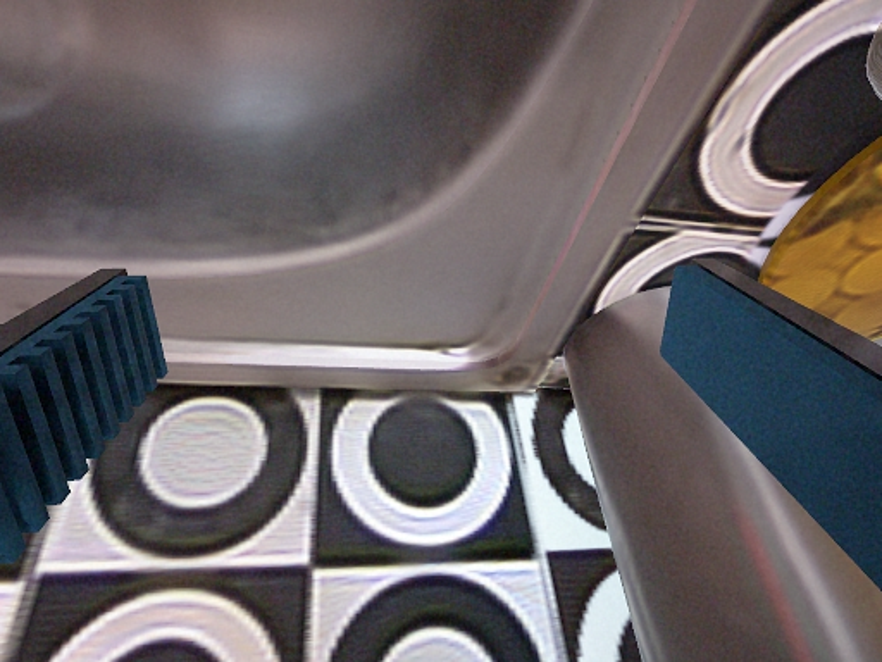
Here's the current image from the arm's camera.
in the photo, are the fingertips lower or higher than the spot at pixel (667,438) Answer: Higher.
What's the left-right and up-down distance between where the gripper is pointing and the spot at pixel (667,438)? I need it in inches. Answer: 3.6 in to the right / 3.4 in down.
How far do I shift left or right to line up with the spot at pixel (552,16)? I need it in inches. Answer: 1.6 in to the right.
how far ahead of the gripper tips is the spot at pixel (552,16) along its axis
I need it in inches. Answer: 3.6 in.
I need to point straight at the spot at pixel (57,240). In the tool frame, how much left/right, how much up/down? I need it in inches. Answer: 5.1 in to the left / 0.8 in down.
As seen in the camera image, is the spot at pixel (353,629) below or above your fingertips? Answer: Below.
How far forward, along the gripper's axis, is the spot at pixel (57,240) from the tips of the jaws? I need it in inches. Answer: 5.0 in.
